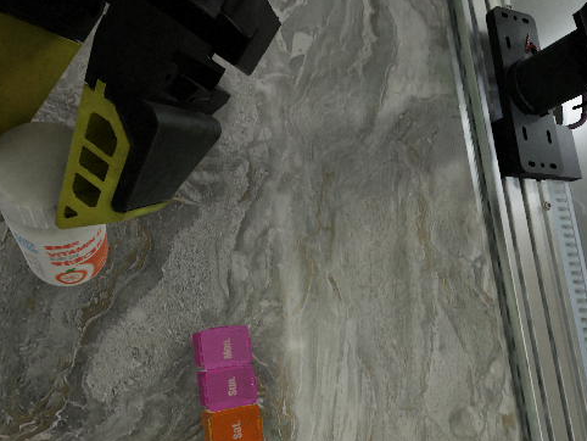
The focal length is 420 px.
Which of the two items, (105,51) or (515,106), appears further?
(515,106)

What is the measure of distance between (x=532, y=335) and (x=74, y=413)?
0.476 meters

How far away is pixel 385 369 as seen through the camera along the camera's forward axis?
390mm

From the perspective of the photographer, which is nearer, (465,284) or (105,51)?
(105,51)

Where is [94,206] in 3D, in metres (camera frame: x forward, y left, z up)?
(0.134, 0.069, 0.005)

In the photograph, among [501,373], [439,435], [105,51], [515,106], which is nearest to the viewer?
[105,51]

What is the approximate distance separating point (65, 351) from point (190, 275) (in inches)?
4.20

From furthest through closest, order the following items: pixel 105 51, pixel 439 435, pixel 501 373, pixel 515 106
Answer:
pixel 515 106, pixel 501 373, pixel 439 435, pixel 105 51

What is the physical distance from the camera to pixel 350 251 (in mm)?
405

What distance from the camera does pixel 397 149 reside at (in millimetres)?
472

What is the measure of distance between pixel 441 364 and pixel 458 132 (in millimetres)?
255

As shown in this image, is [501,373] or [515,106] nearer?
[501,373]

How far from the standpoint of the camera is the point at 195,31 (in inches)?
5.05

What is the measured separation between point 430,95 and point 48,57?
43.8 cm

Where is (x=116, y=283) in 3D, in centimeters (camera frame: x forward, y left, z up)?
(28.4, 13.1, -4.6)

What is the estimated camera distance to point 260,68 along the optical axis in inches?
16.03

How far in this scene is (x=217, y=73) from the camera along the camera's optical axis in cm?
14.3

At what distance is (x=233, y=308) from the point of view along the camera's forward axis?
328 millimetres

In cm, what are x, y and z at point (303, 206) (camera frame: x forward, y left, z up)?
(39.1, -0.2, 0.9)

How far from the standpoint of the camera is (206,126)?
0.489ft

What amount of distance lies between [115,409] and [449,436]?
0.308 m

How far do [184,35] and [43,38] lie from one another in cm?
7.9

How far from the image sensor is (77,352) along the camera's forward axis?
0.842ft
